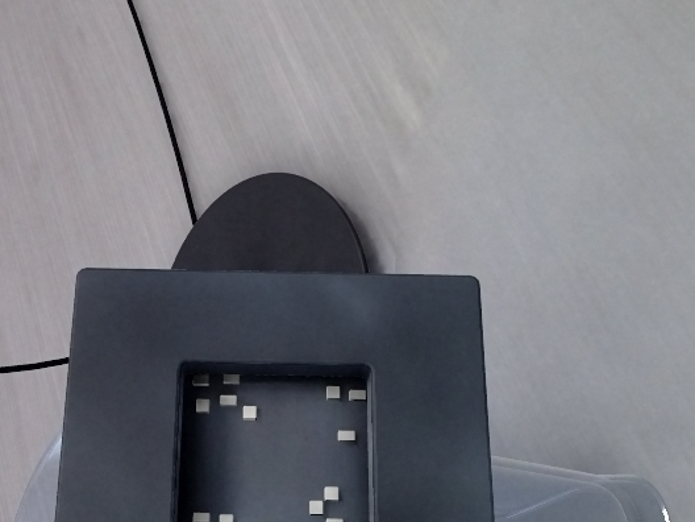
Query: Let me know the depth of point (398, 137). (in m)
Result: ~0.500 meters
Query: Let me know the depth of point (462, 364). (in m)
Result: ~0.114 meters
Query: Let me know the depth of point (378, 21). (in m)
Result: ~0.525 meters
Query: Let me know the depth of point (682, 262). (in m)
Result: ~0.385 meters
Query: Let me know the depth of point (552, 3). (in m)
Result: ~0.449 meters
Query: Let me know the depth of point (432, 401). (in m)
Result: ~0.112 meters
